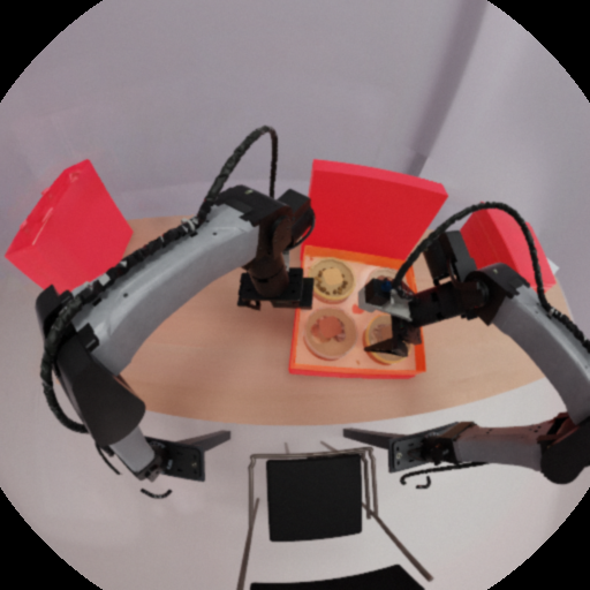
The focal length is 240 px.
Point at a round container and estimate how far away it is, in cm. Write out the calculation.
Location: (333, 332)
Endpoints: (303, 333), (358, 333)
Apparent span = 358 − 303 = 55 px
Real span ≈ 11.4 cm
Distance from the camera = focal length × real span / apparent span = 240 × 11.4 / 55 = 49.7 cm
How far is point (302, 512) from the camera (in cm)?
60.4
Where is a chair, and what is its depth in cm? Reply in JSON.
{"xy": [323, 500], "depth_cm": 62.8}
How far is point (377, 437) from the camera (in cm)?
68.7
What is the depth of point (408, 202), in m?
0.446
